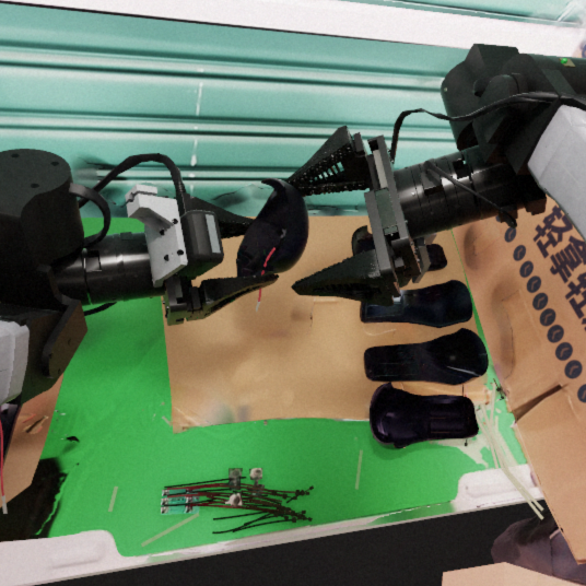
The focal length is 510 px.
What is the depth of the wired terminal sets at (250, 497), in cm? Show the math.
Actual size ≈ 14.7 cm
Edges: (160, 507), (309, 492)
Size in pixels = √((309 − 160)² + (507 − 492)²) = 150 px
Distance from the camera = focal length × actual size ÷ size in pixels = 510 × 14.7 ÷ 150 = 50.0 cm
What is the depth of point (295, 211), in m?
0.403
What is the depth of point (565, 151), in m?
0.290
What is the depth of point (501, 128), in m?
0.322
